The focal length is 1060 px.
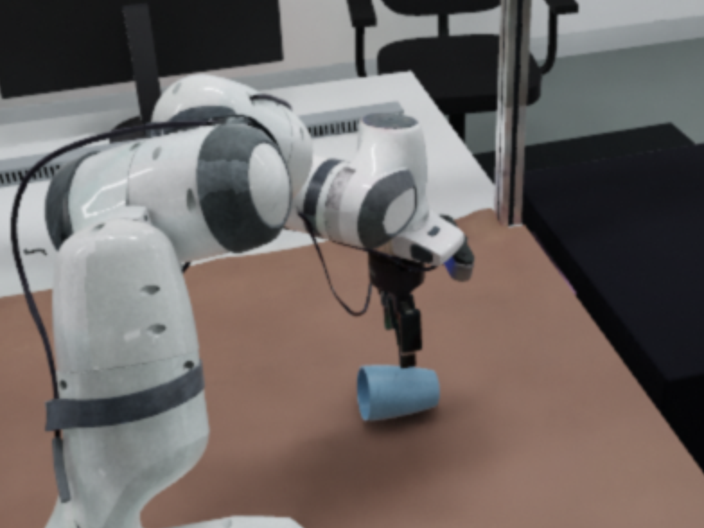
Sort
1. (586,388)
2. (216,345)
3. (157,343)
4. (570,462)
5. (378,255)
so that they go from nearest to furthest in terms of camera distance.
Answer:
(157,343) → (378,255) → (570,462) → (586,388) → (216,345)

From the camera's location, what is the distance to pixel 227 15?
7.354 ft

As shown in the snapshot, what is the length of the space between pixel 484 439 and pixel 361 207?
0.46 meters

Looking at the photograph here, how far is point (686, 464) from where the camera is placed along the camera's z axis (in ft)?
4.74

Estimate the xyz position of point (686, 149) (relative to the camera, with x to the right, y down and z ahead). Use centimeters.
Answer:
(72.9, -24.8, 229.6)

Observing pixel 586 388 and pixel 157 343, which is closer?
pixel 157 343

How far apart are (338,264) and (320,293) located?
89 millimetres

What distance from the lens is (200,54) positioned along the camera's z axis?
2.27 meters

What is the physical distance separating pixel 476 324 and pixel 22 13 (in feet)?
3.71

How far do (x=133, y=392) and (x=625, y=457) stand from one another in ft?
2.87

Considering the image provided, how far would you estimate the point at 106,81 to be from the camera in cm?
225.5

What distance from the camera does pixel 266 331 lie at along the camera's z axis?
67.95 inches

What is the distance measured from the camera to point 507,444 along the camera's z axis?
4.888 ft

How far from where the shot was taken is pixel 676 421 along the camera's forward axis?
1733mm

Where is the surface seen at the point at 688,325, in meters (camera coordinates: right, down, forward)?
(0.568, 0.104, 1.788)

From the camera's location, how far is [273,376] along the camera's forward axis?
163.3 cm

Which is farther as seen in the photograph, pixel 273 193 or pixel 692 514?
pixel 692 514

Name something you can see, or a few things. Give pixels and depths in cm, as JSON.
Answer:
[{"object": "blue cup", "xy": [404, 390], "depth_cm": 150.3}]
